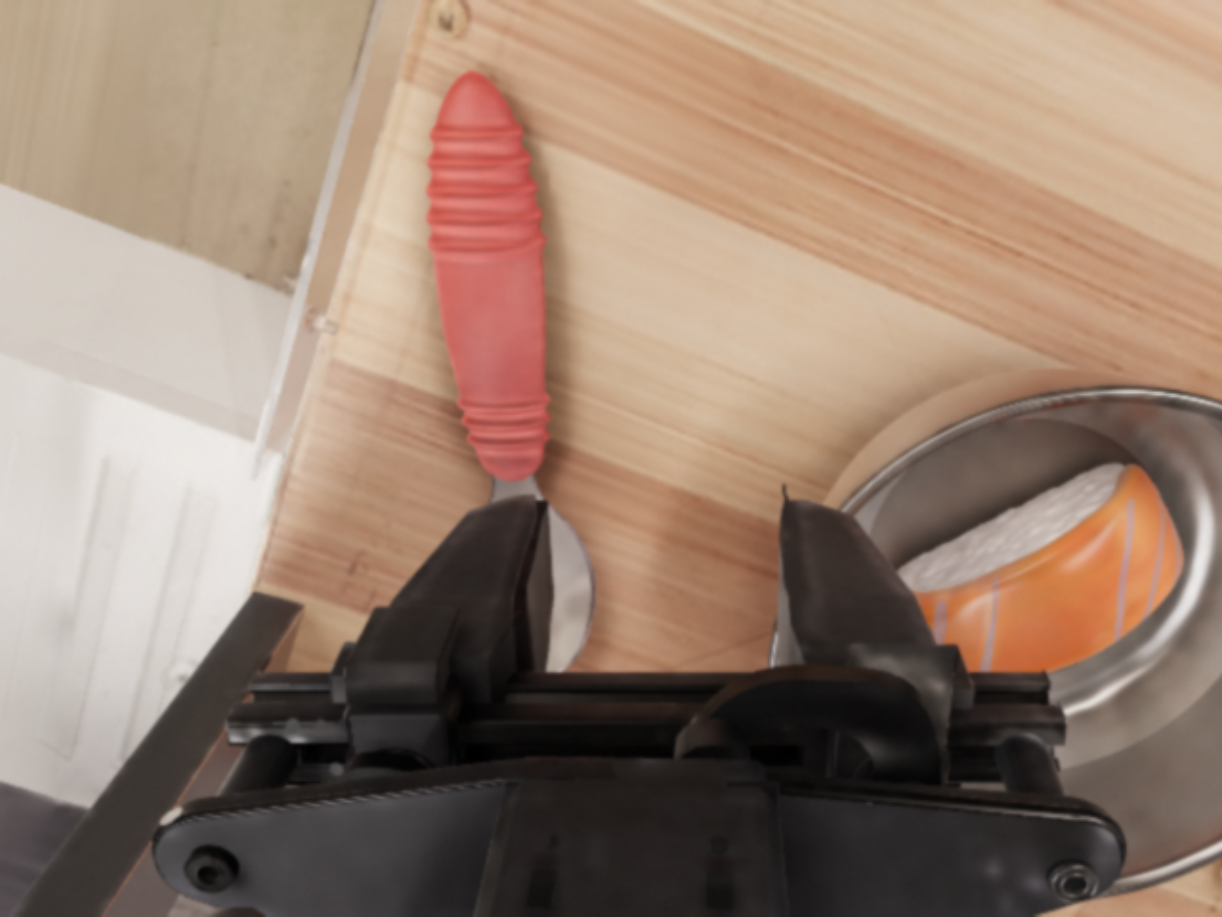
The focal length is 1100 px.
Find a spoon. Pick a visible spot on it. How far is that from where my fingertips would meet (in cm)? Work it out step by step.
Where the fingertips would meet: at (663, 552), depth: about 17.3 cm
Spoon: at (487, 249), depth: about 21.0 cm
Forward = object depth - fingertip depth = 21.0 - 17.3 = 3.7 cm
Right of the fingertips: about -3.5 cm
Down from the fingertips: about -5.5 cm
Distance = sqrt(forward^2 + right^2 + down^2) = sqrt(3.7^2 + (-3.5)^2 + (-5.5)^2) = 7.5 cm
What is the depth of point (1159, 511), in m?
0.228
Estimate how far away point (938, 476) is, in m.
0.241
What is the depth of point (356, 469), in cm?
24.3
